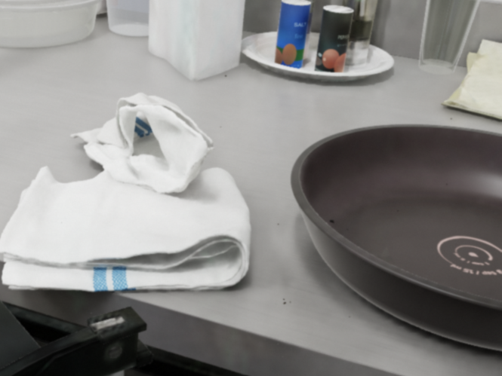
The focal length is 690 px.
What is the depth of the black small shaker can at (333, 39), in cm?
95.2
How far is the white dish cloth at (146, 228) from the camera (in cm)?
52.5
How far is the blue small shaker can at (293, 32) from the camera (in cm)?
95.2
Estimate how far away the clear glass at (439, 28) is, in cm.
99.7
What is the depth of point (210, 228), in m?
0.538
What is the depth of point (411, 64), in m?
1.066
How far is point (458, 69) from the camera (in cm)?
105.9
